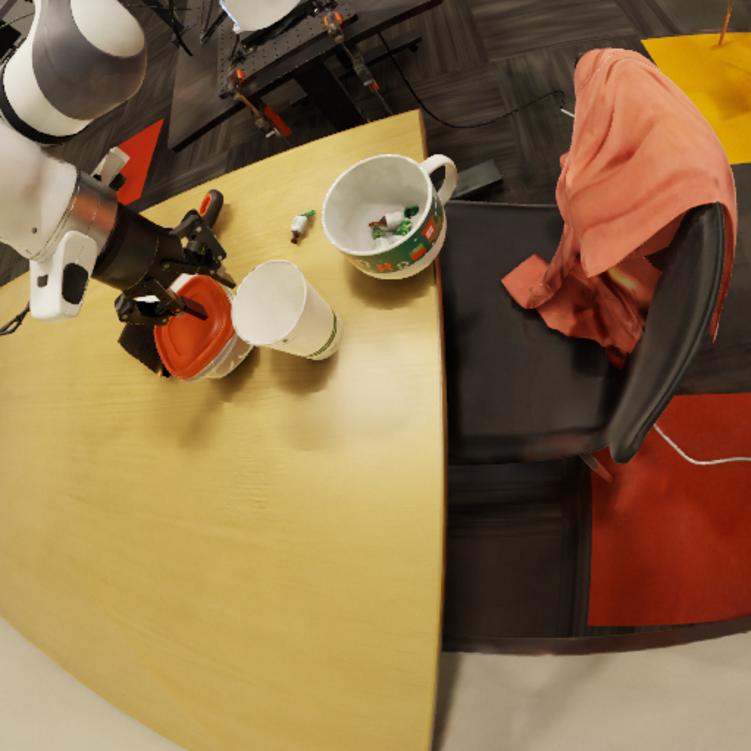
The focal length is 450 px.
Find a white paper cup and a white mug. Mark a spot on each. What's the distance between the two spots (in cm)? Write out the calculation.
White paper cup: at (303, 315), depth: about 41.3 cm
White mug: at (368, 193), depth: about 49.3 cm
Offset in the image plane: about 15.8 cm
Depth offset = 49.3 - 41.3 = 8.0 cm
Distance = sqrt(offset in the image plane^2 + depth offset^2) = sqrt(15.8^2 + 8.0^2) = 17.7 cm
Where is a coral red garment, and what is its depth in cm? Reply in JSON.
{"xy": [622, 140], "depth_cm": 34.4}
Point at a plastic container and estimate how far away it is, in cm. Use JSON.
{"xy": [224, 359], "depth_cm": 49.7}
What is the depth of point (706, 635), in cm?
58.2
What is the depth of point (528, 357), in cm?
65.6
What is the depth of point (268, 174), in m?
0.655
